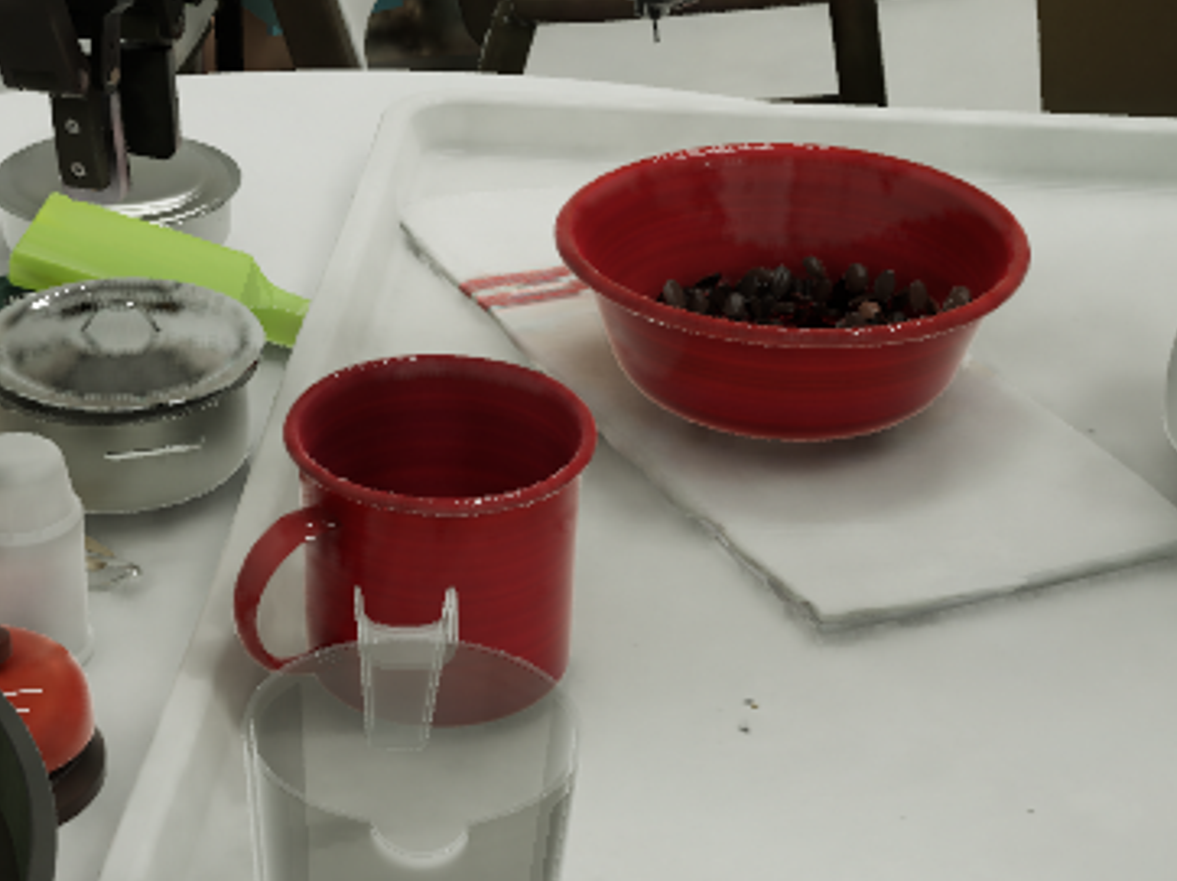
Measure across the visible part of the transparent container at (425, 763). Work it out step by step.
Physical size: about 7.9 cm
Edge pixels: (247, 763), (581, 763)
Apparent size = 581 - 247 = 334 px
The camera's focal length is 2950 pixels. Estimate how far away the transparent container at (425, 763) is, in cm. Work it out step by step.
Distance from the camera = focal length * physical size / apparent size = 2950 * 7.9 / 334 = 69.8 cm
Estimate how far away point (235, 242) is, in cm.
118.6
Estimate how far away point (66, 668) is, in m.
0.834
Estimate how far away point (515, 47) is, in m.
1.892
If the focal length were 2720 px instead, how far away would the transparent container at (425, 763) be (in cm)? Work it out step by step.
Distance from the camera = focal length * physical size / apparent size = 2720 * 7.9 / 334 = 64.3 cm
